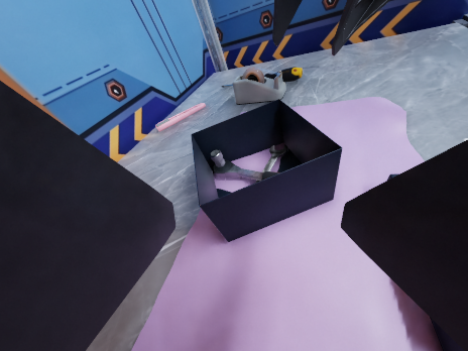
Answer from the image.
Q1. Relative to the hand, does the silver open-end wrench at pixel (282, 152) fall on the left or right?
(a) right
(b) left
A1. (a) right

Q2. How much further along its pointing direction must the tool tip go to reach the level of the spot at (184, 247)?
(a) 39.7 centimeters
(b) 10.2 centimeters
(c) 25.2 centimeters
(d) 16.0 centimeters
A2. (b) 10.2 centimeters

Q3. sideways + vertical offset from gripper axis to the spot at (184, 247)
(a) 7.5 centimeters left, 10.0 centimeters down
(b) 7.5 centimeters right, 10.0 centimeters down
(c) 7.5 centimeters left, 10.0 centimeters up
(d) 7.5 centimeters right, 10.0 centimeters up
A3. (a) 7.5 centimeters left, 10.0 centimeters down

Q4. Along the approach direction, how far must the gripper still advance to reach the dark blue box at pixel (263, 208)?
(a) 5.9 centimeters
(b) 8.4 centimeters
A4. (b) 8.4 centimeters

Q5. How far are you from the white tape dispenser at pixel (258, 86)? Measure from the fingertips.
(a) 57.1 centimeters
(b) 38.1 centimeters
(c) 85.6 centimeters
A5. (b) 38.1 centimeters

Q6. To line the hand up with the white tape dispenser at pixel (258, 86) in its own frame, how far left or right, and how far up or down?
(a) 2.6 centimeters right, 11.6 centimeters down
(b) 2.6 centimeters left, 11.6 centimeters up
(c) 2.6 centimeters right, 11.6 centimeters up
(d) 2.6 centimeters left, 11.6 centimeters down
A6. (c) 2.6 centimeters right, 11.6 centimeters up

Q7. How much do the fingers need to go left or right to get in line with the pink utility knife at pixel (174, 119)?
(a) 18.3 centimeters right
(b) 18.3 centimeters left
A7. (b) 18.3 centimeters left

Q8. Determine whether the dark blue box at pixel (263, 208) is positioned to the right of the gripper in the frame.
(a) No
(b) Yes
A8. (b) Yes

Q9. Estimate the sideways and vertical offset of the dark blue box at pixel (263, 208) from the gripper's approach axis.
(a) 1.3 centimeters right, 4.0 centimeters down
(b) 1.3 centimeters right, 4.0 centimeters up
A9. (a) 1.3 centimeters right, 4.0 centimeters down

